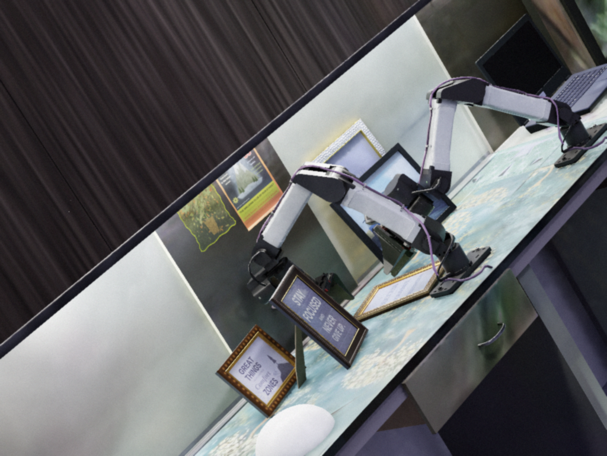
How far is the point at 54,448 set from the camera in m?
3.666

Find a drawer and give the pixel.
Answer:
(472, 363)

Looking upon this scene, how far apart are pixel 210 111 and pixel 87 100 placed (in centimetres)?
31.9

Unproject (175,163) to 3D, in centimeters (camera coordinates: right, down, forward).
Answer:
(-27.4, -13.8, 353.5)

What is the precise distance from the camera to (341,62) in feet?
12.846

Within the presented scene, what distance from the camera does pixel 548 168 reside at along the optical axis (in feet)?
14.311

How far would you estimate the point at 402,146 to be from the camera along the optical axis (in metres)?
4.577

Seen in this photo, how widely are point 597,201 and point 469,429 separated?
0.795 metres

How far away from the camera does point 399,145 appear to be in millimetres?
4493

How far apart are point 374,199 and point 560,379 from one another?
654 millimetres

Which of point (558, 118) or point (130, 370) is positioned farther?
point (558, 118)

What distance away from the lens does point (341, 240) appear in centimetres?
435.6

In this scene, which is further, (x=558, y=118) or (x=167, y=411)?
(x=558, y=118)

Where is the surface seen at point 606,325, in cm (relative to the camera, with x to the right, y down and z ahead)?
(90.4, 29.0, 491.8)

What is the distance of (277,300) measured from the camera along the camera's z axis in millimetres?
3783

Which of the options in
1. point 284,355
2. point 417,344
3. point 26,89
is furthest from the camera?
point 284,355

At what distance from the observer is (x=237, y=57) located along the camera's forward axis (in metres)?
3.709

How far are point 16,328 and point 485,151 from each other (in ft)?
6.468
